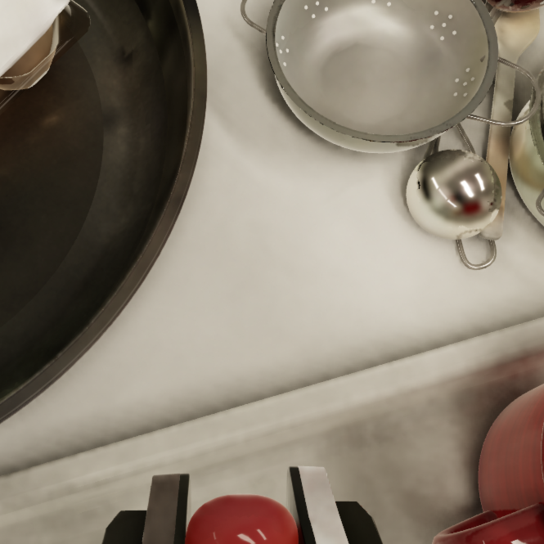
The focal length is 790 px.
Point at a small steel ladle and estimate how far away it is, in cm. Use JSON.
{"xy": [441, 196], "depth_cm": 32.6}
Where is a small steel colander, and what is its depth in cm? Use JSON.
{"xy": [356, 74], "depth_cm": 36.0}
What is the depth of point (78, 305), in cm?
31.9
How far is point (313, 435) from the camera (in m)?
0.298
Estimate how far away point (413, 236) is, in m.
0.341
